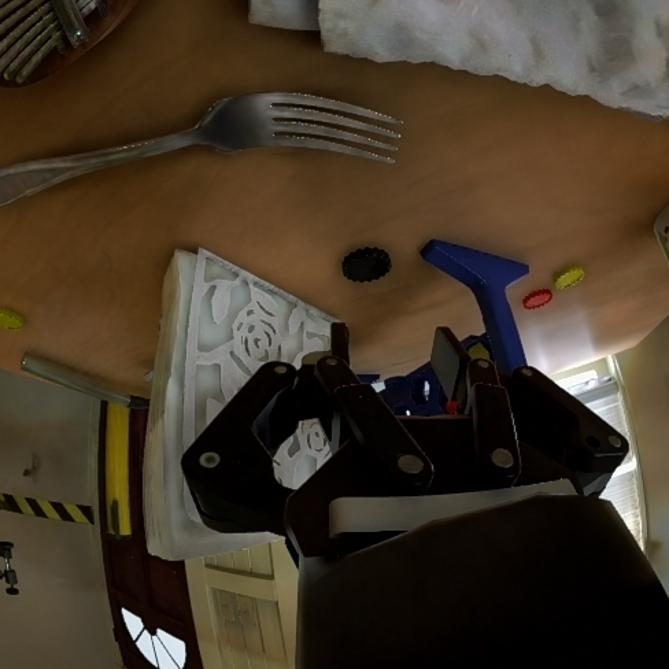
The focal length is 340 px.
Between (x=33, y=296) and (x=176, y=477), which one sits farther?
(x=33, y=296)

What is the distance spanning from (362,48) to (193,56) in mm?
59

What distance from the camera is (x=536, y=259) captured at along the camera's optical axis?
0.228 m

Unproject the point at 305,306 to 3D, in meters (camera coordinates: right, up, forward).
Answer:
(-0.022, 0.021, 0.253)

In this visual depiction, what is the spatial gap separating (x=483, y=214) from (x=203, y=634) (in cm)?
149.0

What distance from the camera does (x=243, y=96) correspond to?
101 mm

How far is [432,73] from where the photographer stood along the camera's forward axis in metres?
0.100

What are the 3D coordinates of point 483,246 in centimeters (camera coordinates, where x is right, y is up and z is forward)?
(10.0, 6.0, 20.9)

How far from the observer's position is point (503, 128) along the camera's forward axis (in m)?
0.123

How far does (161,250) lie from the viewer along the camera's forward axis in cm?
17.7

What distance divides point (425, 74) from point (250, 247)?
0.132m

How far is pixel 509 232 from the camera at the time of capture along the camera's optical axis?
19.6 centimetres

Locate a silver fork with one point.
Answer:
[13, 184]

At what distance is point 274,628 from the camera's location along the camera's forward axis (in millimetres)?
778

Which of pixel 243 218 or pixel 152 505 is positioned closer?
pixel 152 505

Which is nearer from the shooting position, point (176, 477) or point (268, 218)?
point (176, 477)

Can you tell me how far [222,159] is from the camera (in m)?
0.130

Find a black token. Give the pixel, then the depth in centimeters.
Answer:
(361, 270), 21.7 centimeters

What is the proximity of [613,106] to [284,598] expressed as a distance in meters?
1.155

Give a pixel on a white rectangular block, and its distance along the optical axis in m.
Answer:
(229,381), 0.174 m
